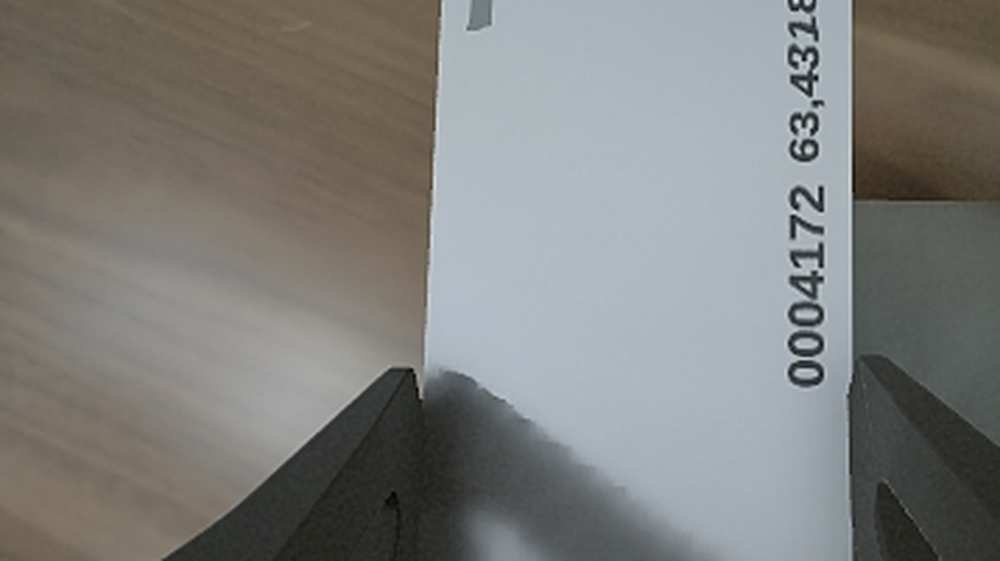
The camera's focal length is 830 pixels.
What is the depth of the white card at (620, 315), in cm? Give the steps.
True span: about 5.4 cm
Endpoints: (427, 315), (851, 315)
Span in the image = 851 - 427 = 424 px
Depth = focal length * true span / span in the image = 830 * 5.4 / 424 = 10.6 cm
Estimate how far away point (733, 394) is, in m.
0.104
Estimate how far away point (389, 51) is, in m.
0.196
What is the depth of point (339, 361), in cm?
18.7
